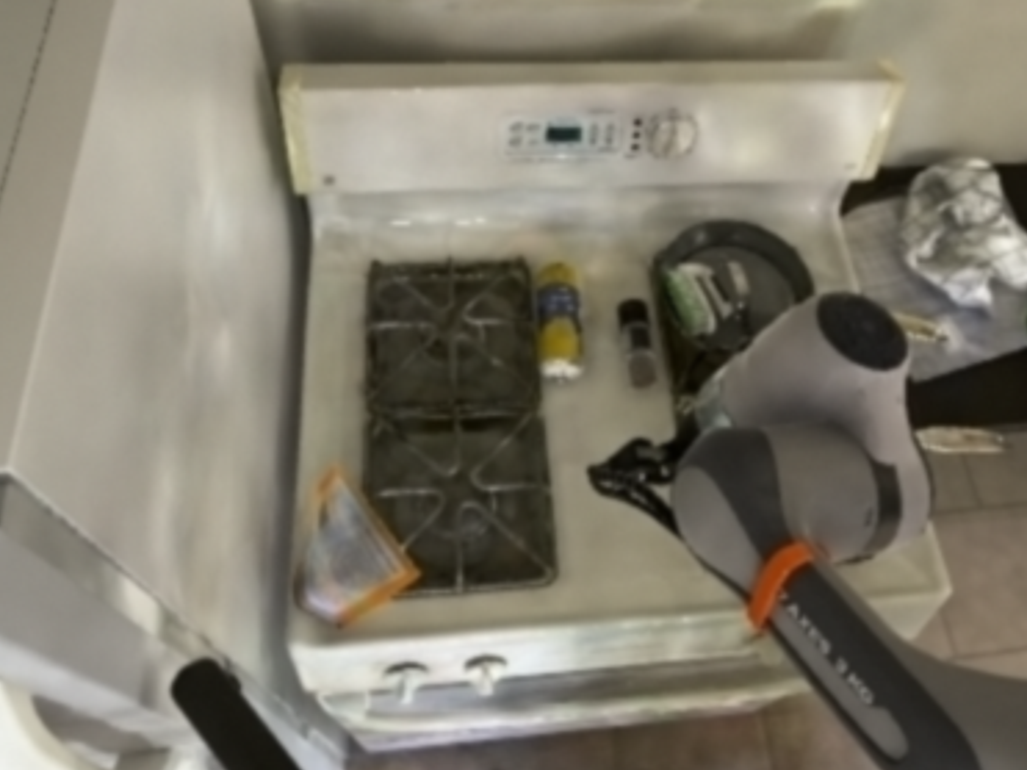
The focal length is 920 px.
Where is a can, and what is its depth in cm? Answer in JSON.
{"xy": [568, 311], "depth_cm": 117.7}
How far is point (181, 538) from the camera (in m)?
0.71
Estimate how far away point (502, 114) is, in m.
1.10
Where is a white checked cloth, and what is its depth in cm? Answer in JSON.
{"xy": [953, 203], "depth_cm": 152.6}
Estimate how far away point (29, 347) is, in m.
0.47
